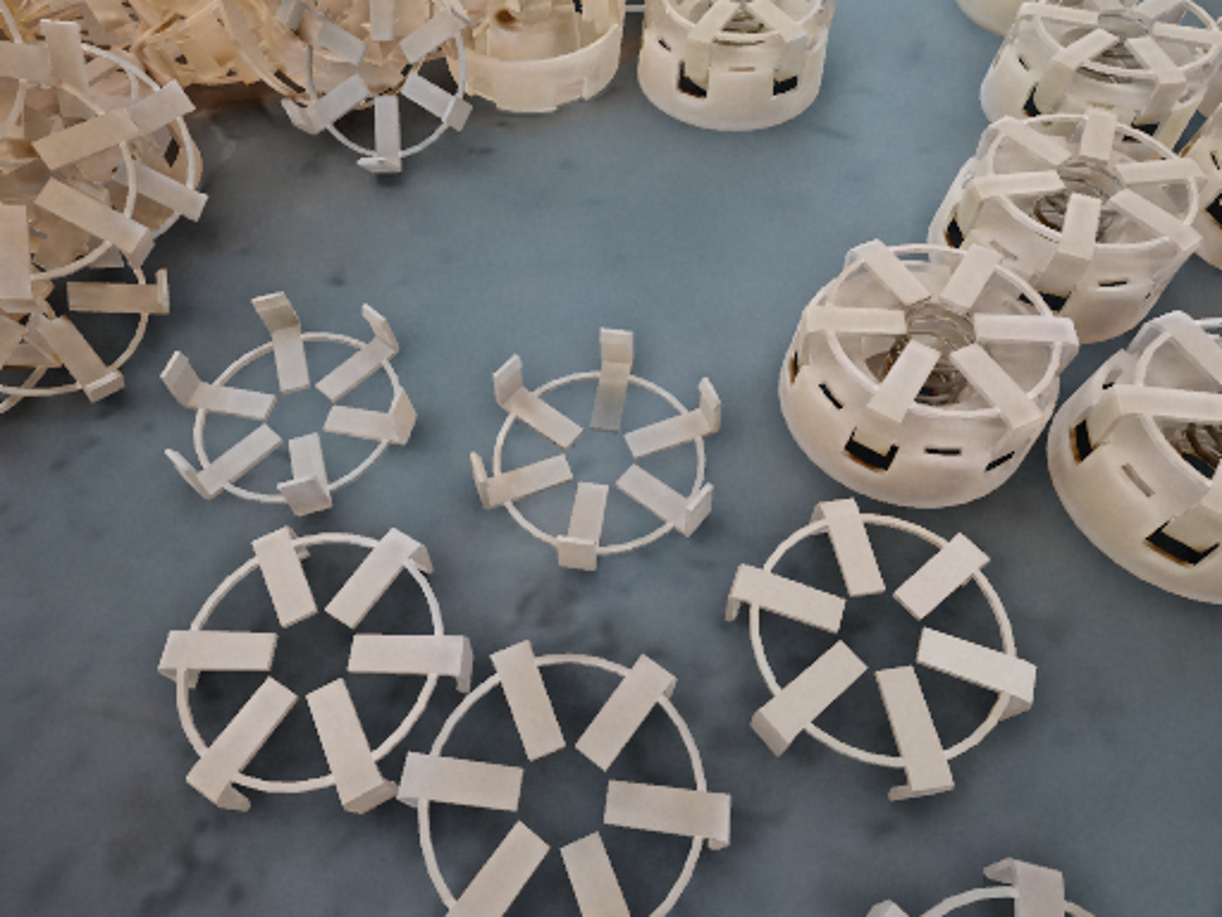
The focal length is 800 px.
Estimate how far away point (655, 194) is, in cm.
25.8
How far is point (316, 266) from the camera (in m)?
0.242
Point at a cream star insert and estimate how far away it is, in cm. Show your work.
Position in the image: (447, 657)
Endpoints: (157, 666), (472, 672)
Size in the image = sqrt((472 - 157)^2 + (672 - 666)^2) = 315 px
Real size ≈ 6.5 cm
Depth = focal length * real size / size in the image = 800 * 6.5 / 315 = 16.5 cm
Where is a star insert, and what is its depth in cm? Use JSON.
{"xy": [142, 294], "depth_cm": 22.3}
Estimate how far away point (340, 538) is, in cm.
17.9
